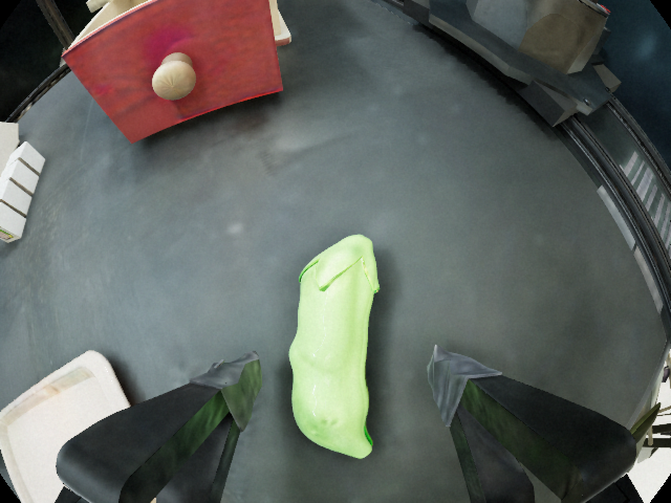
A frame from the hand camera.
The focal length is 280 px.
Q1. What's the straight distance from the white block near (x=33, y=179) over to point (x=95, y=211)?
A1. 13.7cm

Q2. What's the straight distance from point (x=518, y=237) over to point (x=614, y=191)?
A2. 13.9cm

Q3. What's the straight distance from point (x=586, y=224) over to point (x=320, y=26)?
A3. 29.0cm

